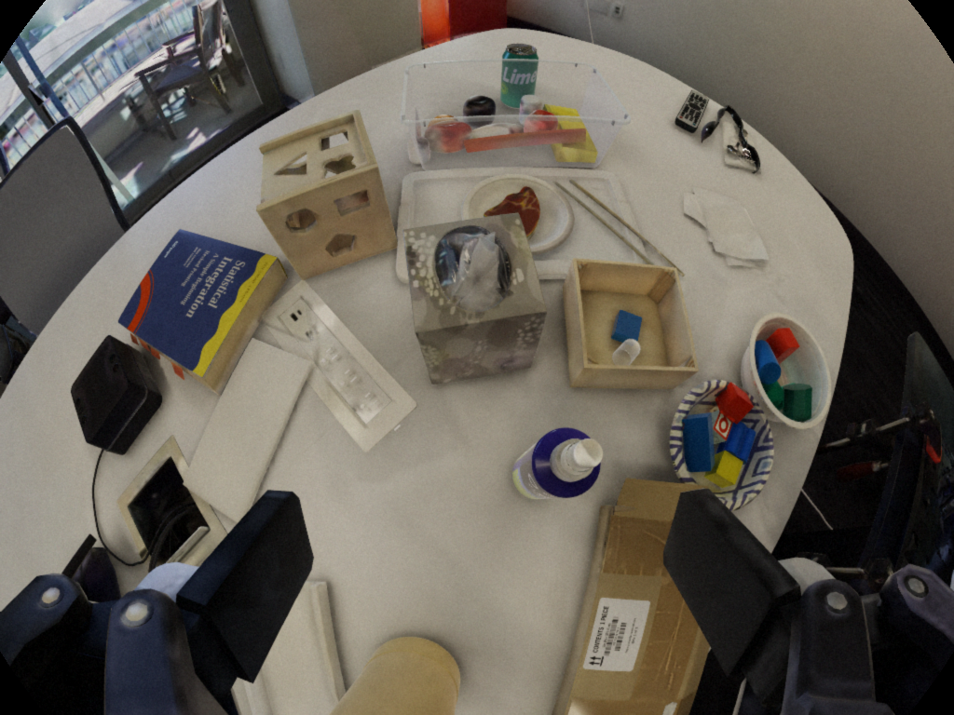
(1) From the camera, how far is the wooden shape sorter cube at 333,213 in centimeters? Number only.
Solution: 39.3
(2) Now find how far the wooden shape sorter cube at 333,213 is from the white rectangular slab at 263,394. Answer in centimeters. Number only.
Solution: 22.4
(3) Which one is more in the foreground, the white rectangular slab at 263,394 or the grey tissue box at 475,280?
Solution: grey tissue box
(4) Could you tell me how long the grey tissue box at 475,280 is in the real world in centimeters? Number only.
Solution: 16.3
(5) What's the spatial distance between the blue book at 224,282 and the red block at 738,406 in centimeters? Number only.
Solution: 63.9
